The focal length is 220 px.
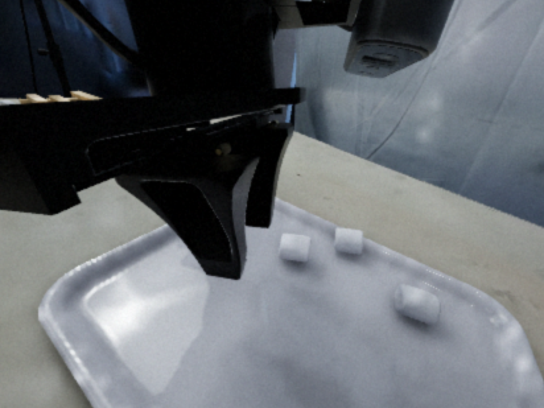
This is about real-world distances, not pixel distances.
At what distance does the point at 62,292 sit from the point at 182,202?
0.101 meters

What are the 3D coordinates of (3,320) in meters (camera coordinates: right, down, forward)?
(-0.145, 0.062, 0.140)

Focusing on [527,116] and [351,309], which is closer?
[351,309]

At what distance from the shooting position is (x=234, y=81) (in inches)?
3.19

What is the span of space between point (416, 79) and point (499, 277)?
1.499ft

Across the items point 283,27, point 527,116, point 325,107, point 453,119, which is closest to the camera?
point 283,27

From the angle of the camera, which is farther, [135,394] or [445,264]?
[445,264]

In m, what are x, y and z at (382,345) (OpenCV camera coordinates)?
(0.069, 0.084, 0.139)

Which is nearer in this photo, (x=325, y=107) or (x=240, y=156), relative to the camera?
(x=240, y=156)

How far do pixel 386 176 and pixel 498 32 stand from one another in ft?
1.059

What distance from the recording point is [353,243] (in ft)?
0.623

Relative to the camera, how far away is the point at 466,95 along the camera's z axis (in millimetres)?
404

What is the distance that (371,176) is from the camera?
0.384m

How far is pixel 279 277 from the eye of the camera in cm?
17.5

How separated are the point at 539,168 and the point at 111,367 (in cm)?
61.4

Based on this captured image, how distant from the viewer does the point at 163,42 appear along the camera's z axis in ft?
0.245

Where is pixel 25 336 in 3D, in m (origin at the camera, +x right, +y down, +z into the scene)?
(-0.128, 0.067, 0.135)

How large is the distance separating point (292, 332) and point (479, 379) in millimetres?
108

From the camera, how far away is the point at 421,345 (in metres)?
0.141

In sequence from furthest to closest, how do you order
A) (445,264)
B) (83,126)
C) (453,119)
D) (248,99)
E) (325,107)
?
(325,107) → (453,119) → (445,264) → (248,99) → (83,126)

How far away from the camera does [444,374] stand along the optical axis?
0.421ft

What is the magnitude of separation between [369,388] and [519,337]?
0.365 ft

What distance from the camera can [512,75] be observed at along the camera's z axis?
34.9 centimetres
